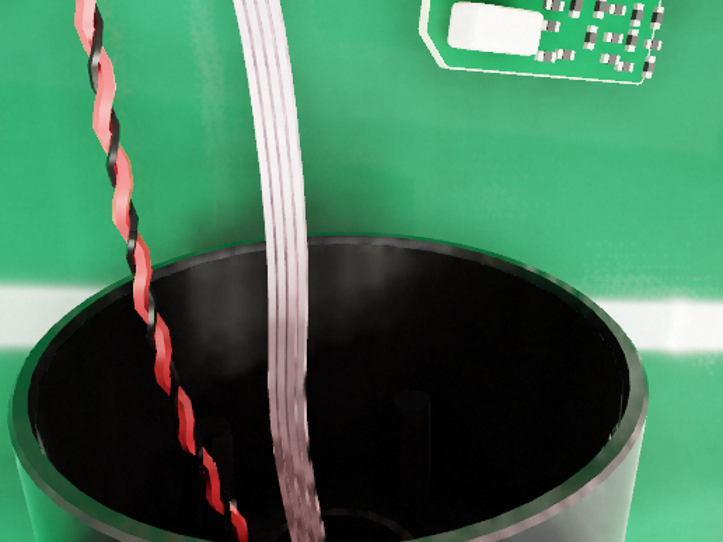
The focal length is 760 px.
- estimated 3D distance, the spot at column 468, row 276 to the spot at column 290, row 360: 3 cm.
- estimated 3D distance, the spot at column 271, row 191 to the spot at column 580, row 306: 3 cm.
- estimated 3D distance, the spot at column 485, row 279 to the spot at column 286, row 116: 4 cm.
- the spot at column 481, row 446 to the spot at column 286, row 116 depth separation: 3 cm.
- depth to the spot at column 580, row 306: 8 cm.
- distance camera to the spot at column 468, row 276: 9 cm.
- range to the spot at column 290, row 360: 7 cm.
